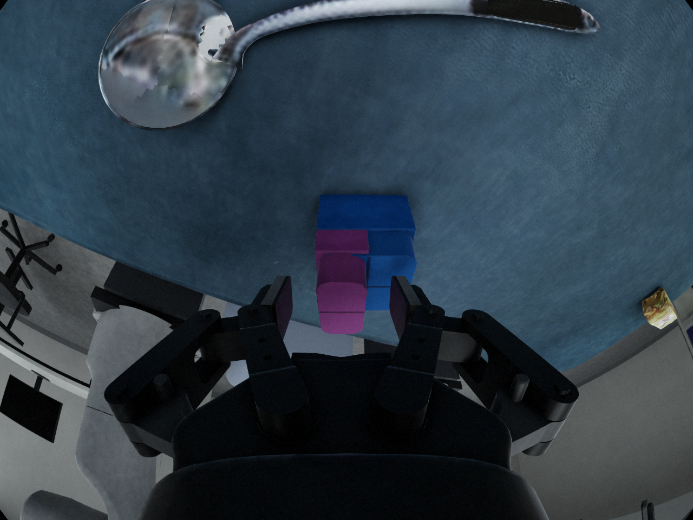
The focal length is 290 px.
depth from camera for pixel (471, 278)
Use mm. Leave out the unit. 280
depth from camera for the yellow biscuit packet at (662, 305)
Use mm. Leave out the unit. 298
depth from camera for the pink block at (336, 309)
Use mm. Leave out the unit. 174
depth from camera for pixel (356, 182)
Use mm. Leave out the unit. 197
